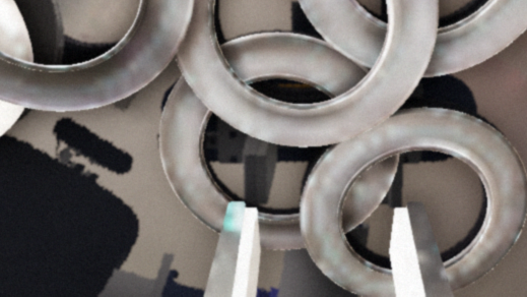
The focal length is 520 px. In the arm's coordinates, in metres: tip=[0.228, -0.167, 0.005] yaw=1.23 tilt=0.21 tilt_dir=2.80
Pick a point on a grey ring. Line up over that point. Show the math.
Grey ring: at (502, 194)
Where the gripper would land: (324, 210)
Gap right in the image ~ 0.051 m
Gap up in the image ~ 0.004 m
Image right, in the arm's axes = (cos(yaw), sin(yaw)) = (cos(1.23), sin(1.23)) = (0.334, 0.942)
Image up, in the arm's axes = (-sin(yaw), cos(yaw)) = (-0.942, 0.334)
Move = gap right * image right + gap up * image up = 0.051 * (0.334, 0.942) + 0.004 * (-0.942, 0.334) = (0.013, 0.049) m
Goal = tip + move = (0.228, -0.167) + (0.013, 0.049) = (0.241, -0.118) m
Distance to move = sqrt(0.013**2 + 0.049**2) = 0.051 m
Lined up before moving (within 0.02 m)? 0.051 >= 0.02, so no
